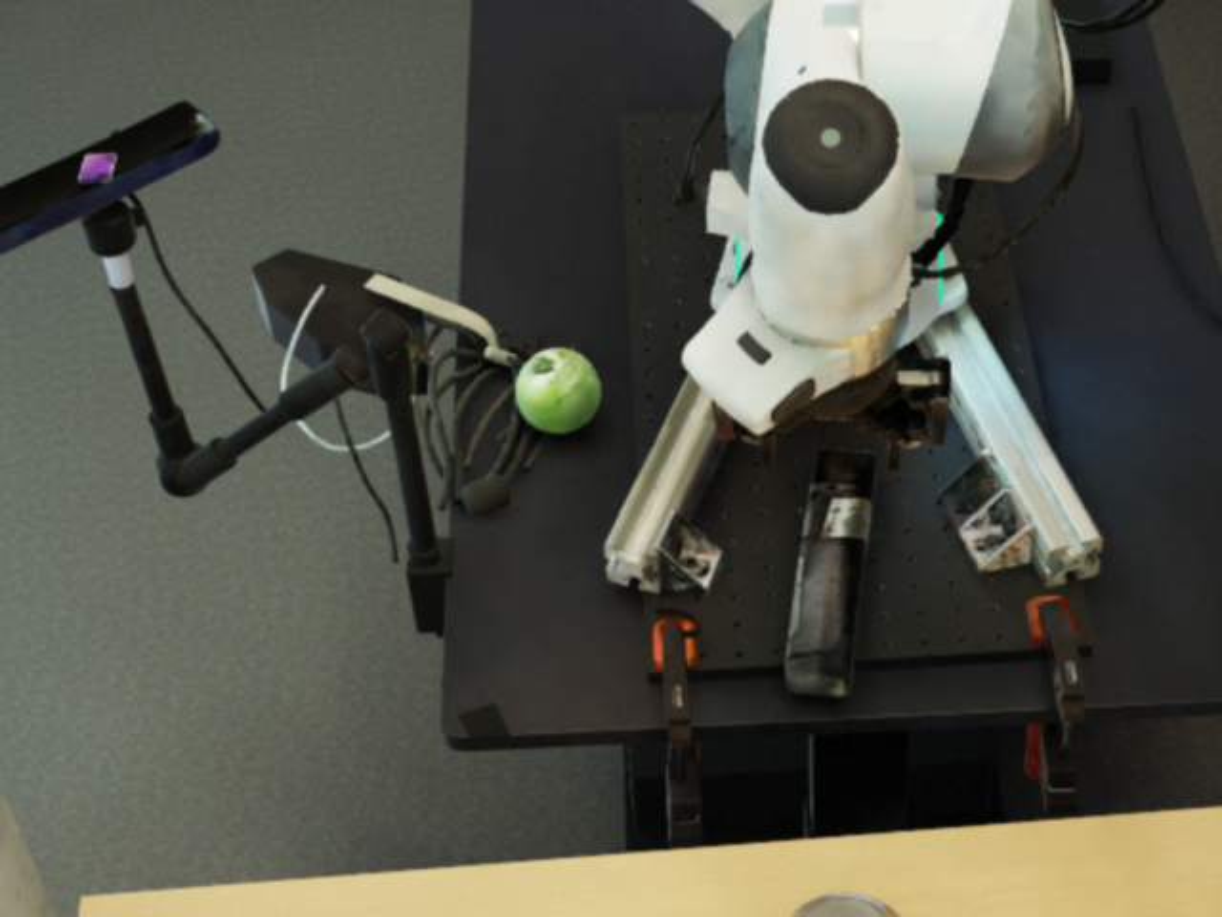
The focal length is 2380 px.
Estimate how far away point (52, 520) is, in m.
2.793
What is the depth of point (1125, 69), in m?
2.059
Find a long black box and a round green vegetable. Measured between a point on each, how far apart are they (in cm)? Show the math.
Long black box: pixel (835, 541), depth ~ 164.9 cm
Round green vegetable: pixel (556, 377), depth ~ 175.4 cm
Difference across the image ~ 22.8 cm
Depth difference = 175.4 - 164.9 = 10.5 cm
Distance = sqrt(difference across the image**2 + depth difference**2) = sqrt(22.8**2 + 10.5**2) = 25.1 cm
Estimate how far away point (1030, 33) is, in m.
1.248
